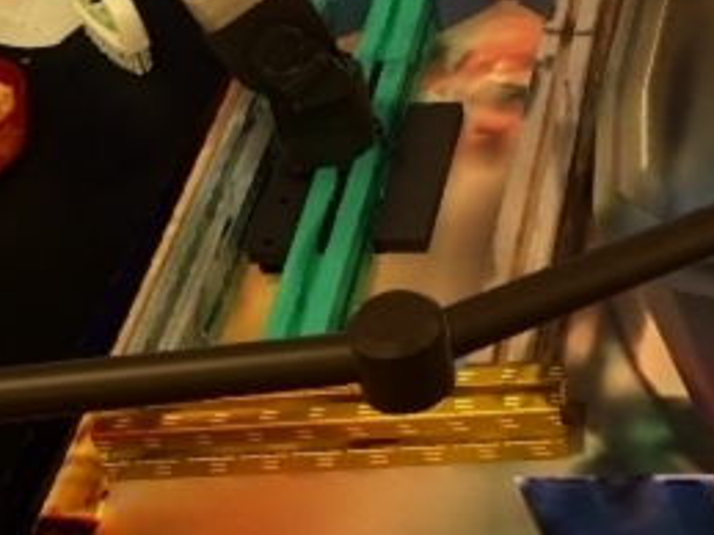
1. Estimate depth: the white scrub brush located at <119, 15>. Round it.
145 centimetres
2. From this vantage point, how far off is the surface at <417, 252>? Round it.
118 centimetres
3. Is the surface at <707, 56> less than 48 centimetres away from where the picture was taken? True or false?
false
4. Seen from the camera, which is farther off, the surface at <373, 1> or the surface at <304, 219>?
the surface at <373, 1>
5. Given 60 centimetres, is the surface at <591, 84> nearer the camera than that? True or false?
false
